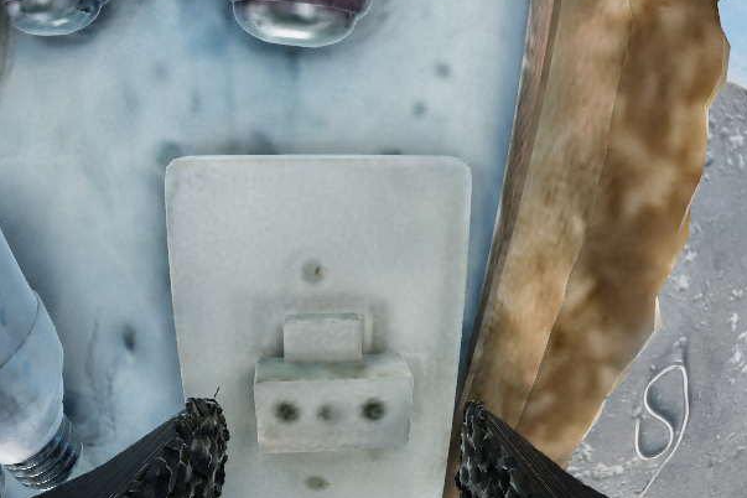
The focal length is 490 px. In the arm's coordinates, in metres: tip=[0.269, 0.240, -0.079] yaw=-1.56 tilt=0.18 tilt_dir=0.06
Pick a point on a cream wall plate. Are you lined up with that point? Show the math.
Cream wall plate: at (346, 454)
Where the gripper would land: (342, 406)
Gap right in the picture ≈ 0.001 m
Gap up in the picture ≈ -0.023 m
Picture right, in the arm's axes = (cos(yaw), sin(yaw)) = (cos(-1.56), sin(-1.56)) = (0.011, -1.000)
Picture up, in the arm's axes = (-sin(yaw), cos(yaw)) = (1.000, 0.011)
Move = gap right × picture right + gap up × picture up = 0.001 × (0.011, -1.000) + (-0.023) × (1.000, 0.011) = (-0.023, -0.001) m
Goal = tip + move = (0.269, 0.240) + (-0.023, -0.001) = (0.246, 0.239) m
Distance to move = √((-0.023)² + (-0.001)²) = 0.023 m
Lined up (within 0.02 m)? 0.023 ≥ 0.02, so no
